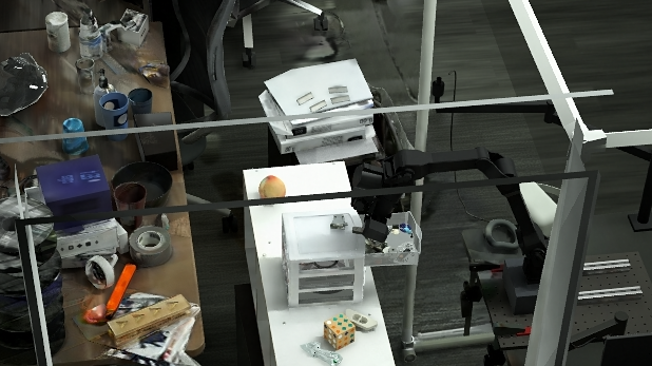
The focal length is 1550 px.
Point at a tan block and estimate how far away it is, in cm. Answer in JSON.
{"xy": [151, 315], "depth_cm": 406.1}
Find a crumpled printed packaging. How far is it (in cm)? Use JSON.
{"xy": [149, 350], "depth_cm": 402.6}
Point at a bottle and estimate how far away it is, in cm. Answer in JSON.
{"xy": [94, 39], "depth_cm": 488.1}
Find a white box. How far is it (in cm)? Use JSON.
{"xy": [109, 237], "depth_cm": 418.1}
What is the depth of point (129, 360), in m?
4.002
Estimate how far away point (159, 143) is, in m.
4.519
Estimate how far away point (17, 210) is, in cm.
382.3
